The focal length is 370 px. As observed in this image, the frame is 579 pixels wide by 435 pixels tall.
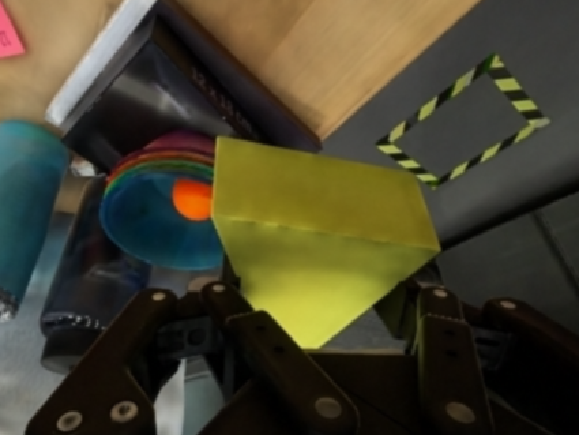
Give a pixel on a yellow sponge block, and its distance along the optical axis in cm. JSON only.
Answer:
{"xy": [301, 240], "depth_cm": 11.4}

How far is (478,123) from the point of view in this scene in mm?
1704

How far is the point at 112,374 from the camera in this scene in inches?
2.89

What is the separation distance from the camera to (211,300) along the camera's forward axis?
107 millimetres

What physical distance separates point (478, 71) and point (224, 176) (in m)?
1.64

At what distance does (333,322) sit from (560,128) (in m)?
1.97

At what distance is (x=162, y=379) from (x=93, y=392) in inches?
1.48

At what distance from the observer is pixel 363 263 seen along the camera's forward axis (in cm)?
12.7

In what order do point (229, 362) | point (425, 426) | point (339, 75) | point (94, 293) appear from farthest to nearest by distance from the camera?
point (339, 75)
point (94, 293)
point (229, 362)
point (425, 426)

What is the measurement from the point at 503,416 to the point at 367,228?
5.8 cm

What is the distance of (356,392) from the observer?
3.20 inches

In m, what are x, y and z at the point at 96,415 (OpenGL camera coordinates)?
(-0.038, -0.039, -0.063)

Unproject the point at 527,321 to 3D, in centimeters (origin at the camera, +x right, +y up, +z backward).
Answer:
(6.7, -3.1, -11.4)

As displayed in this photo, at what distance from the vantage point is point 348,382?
0.275 feet

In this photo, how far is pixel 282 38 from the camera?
30.8 cm

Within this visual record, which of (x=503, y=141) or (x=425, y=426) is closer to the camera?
(x=425, y=426)

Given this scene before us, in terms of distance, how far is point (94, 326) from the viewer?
0.28m

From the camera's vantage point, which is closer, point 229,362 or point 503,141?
point 229,362
